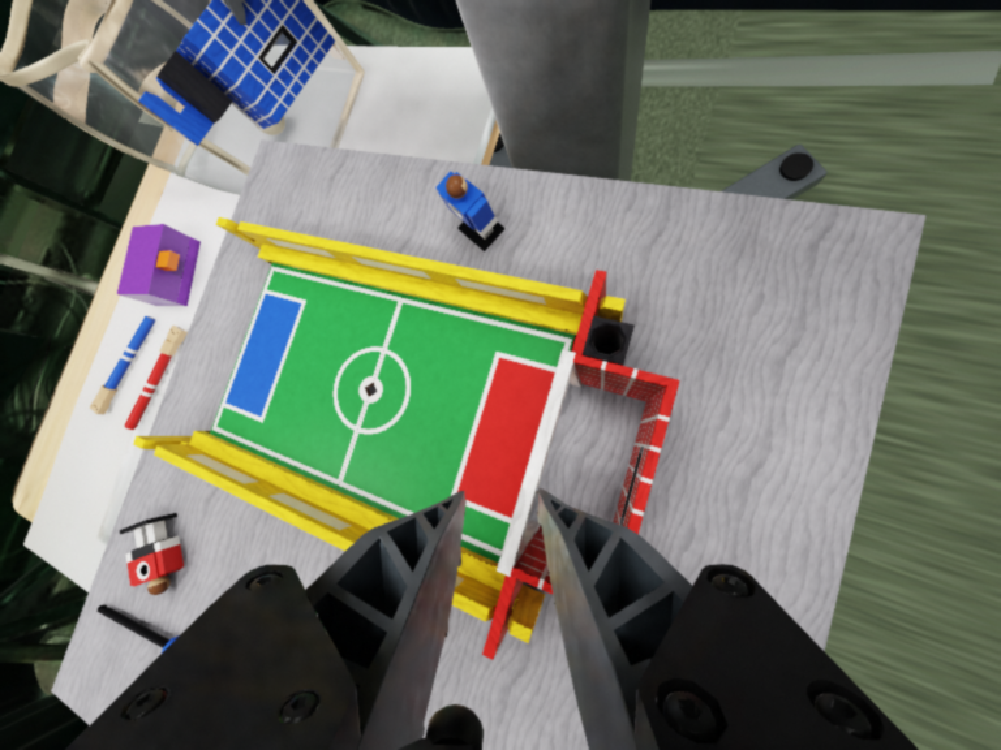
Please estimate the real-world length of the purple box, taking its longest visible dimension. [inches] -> Roughly 4.3in.
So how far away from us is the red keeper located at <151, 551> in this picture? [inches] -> Roughly 10.2in.
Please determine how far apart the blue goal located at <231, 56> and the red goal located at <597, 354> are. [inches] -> Roughly 14.0in.
